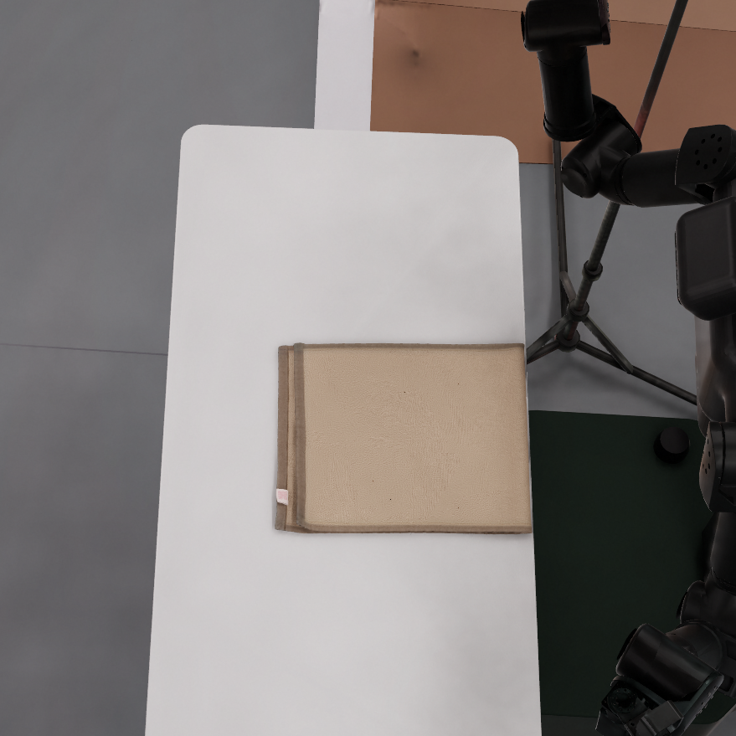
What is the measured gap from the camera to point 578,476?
3.458m

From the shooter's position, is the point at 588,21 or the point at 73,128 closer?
the point at 588,21

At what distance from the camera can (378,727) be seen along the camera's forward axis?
8.978 feet

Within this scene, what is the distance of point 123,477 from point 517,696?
4.107ft

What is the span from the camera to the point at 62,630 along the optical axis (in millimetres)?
3599

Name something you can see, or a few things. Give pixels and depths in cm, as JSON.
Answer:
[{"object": "brown towel", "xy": [467, 473], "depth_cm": 292.0}]

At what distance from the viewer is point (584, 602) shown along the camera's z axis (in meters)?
3.346

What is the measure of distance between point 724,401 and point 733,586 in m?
0.278

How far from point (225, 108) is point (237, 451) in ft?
4.718

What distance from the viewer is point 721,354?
2.417 meters

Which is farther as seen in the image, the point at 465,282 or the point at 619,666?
the point at 465,282

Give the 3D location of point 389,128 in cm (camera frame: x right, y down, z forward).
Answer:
(5.0, -54.9, 414.8)

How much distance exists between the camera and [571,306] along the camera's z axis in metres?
3.744

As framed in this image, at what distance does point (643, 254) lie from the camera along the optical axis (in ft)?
13.249

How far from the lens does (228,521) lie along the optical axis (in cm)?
286.9

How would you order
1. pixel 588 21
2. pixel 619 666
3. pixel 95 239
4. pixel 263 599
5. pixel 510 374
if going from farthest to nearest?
pixel 95 239, pixel 510 374, pixel 263 599, pixel 588 21, pixel 619 666

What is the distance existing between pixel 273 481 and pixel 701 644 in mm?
786

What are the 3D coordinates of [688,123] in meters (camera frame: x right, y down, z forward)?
(0.745, -0.568, 4.192)
